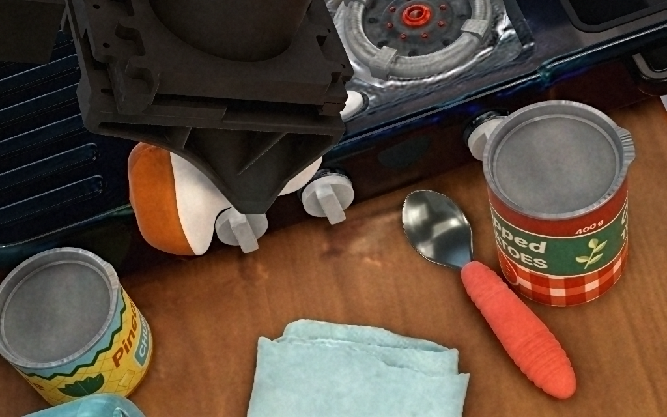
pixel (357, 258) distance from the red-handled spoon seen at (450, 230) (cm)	5
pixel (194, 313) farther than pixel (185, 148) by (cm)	18
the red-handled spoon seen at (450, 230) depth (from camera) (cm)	63
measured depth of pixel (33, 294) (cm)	60
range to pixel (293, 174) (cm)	50
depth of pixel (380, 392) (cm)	58
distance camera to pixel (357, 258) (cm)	64
